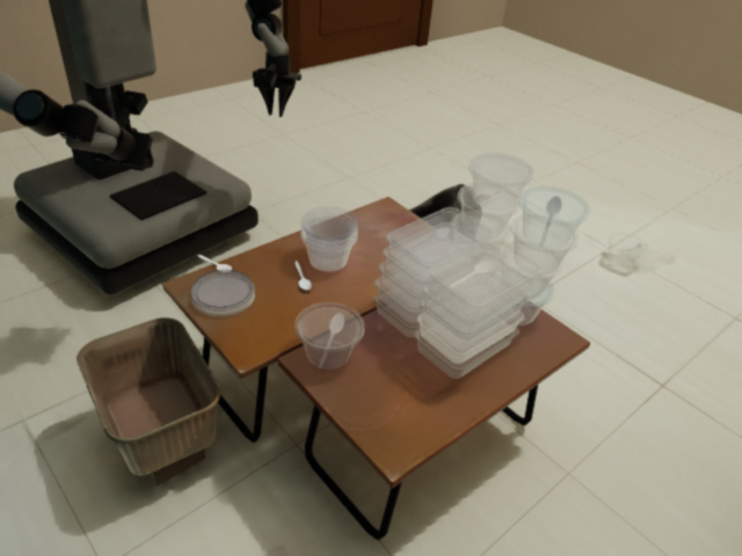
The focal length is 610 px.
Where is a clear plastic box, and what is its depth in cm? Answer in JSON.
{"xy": [427, 329], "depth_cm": 105.9}
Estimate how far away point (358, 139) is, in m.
2.399
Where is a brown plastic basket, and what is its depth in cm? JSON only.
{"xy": [152, 378], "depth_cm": 127.7}
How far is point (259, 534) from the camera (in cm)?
111.6
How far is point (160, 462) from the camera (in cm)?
110.8
